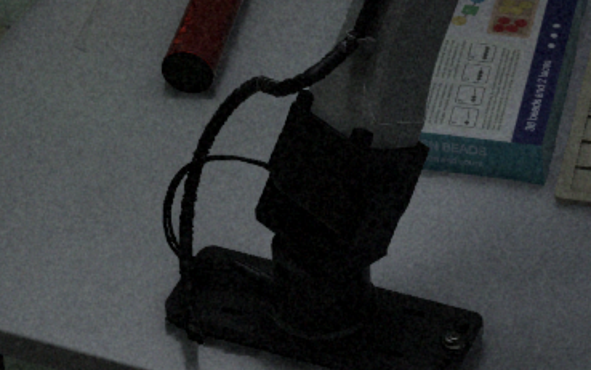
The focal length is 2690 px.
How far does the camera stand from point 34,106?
193.2cm

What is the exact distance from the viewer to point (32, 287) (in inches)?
70.24

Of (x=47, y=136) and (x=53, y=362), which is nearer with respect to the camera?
(x=53, y=362)

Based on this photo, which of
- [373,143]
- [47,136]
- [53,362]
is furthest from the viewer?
[47,136]

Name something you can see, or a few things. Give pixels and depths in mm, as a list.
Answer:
- red handheld microphone (204, 12): 1945 mm

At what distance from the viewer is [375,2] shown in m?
1.60

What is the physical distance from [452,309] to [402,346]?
0.05 m

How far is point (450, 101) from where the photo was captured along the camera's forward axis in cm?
186.7

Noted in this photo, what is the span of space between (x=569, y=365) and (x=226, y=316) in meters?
0.22

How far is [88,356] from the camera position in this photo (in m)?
1.74

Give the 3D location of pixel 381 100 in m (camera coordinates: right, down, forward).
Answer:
(0.052, -0.051, 1.622)

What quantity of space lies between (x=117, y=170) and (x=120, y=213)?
1.83 inches

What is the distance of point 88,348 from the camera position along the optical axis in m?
1.74

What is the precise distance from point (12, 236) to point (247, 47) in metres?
0.26

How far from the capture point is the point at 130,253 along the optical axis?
5.926 feet

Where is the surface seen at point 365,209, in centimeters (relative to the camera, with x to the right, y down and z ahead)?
(4.3, 1.5, 163.8)

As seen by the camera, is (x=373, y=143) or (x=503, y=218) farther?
(x=503, y=218)

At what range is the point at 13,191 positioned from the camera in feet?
6.10
